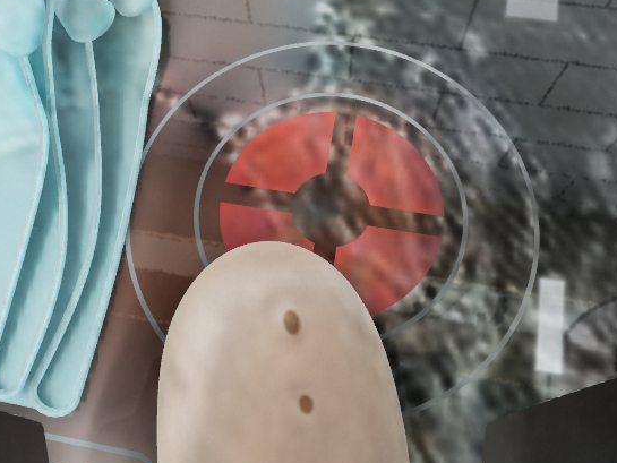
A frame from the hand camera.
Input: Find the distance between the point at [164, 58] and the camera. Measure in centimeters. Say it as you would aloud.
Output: Fourteen centimetres.
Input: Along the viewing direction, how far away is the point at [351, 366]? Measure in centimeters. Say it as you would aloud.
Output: Nine centimetres.
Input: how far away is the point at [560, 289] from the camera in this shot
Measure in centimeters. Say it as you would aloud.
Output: Twelve centimetres.
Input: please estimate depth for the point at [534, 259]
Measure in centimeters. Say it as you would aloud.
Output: Thirteen centimetres.
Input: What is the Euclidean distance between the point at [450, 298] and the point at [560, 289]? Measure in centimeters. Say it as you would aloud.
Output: Two centimetres.
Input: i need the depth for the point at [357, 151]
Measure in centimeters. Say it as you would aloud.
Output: Thirteen centimetres.
